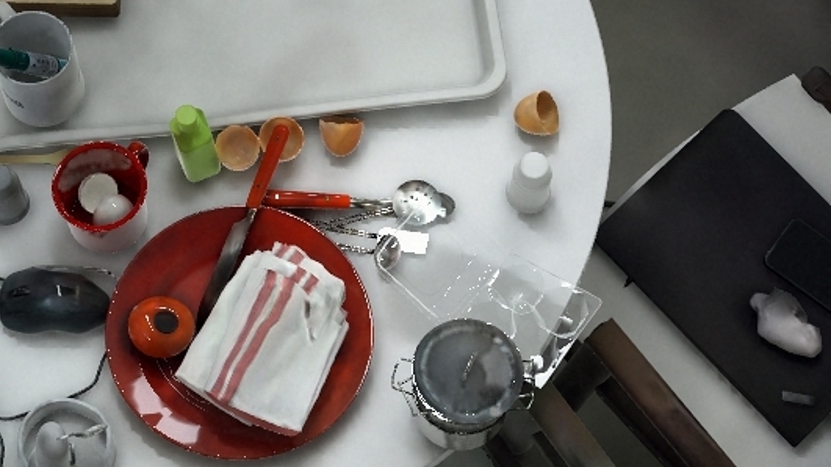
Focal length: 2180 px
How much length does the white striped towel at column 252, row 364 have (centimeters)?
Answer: 16
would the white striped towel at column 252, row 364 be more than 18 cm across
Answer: No
